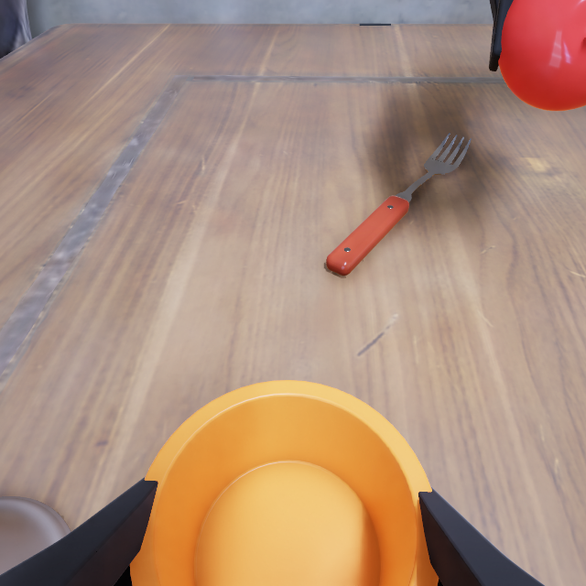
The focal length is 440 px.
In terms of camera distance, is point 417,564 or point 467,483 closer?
point 417,564

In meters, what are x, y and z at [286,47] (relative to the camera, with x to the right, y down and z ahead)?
(-0.009, -0.329, 0.589)

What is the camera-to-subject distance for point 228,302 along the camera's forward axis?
0.846 feet

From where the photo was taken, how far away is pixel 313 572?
107mm

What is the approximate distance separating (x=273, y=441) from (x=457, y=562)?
0.194 ft

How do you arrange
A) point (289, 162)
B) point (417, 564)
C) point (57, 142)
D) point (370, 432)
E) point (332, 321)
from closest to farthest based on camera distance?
1. point (417, 564)
2. point (370, 432)
3. point (332, 321)
4. point (289, 162)
5. point (57, 142)

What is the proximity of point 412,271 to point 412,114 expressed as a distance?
23.1cm

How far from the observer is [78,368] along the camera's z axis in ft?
0.744

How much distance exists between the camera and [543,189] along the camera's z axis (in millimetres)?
336

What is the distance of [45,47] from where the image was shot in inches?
23.93

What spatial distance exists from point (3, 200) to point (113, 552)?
347mm

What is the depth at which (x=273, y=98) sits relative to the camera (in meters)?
0.468

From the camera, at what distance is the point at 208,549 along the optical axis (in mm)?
111

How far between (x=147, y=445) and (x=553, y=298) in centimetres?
23.3

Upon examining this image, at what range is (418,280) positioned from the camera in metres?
0.268

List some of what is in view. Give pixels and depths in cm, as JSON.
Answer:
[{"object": "fork", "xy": [385, 216], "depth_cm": 29.6}]

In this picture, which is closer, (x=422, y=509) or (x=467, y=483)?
(x=422, y=509)

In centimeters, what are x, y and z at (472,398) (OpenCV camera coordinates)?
(8.5, 5.1, 21.0)
